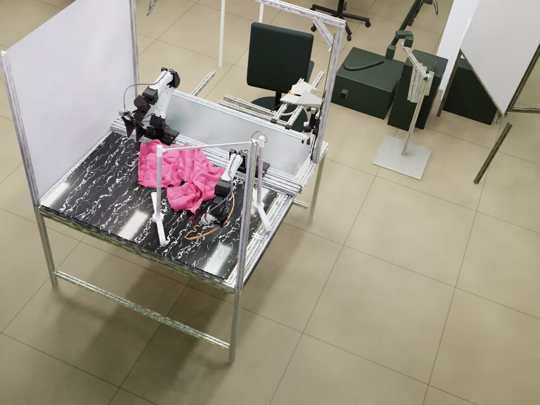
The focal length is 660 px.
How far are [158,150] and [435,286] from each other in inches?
86.42

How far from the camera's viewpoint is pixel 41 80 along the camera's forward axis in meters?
3.269

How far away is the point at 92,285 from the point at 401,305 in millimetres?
1980

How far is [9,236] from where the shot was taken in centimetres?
435.5

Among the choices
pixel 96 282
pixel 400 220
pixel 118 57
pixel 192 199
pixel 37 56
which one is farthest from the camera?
pixel 400 220

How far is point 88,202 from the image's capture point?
3607mm

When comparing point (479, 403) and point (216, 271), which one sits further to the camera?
point (479, 403)

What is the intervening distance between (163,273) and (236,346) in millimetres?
711

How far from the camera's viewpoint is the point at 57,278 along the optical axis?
4.158 metres

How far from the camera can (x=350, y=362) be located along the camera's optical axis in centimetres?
393.4

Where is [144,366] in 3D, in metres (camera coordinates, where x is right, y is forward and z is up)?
(-0.721, 3.784, -0.946)

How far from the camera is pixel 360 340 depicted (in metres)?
4.047

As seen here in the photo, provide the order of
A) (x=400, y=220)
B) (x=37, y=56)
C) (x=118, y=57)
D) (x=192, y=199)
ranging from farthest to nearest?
(x=400, y=220)
(x=118, y=57)
(x=192, y=199)
(x=37, y=56)

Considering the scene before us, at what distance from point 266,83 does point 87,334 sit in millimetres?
2261

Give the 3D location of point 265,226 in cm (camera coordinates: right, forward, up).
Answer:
(-2.4, 357.6, -13.1)

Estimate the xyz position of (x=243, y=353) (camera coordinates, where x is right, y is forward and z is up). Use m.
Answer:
(-0.155, 3.909, -0.896)

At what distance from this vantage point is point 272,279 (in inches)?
169.93

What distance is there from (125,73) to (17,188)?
130.3 cm

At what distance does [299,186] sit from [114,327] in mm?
1395

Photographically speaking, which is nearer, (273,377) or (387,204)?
(273,377)

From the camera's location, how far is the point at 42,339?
12.604 feet

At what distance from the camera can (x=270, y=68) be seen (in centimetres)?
487.6

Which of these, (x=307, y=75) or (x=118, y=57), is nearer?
(x=118, y=57)
